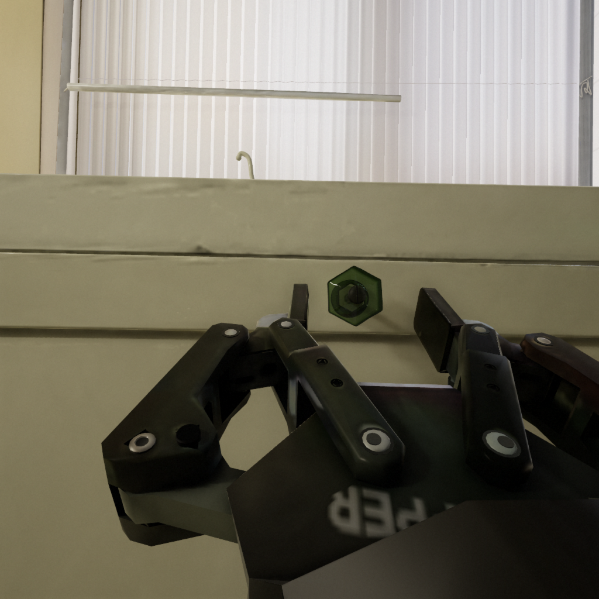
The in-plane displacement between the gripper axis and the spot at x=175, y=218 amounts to 0.104 m to the left and 0.028 m up.
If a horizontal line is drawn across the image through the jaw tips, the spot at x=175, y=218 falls above it.
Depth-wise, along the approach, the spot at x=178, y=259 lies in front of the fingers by 0.036 m.
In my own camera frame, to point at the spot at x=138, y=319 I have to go down.
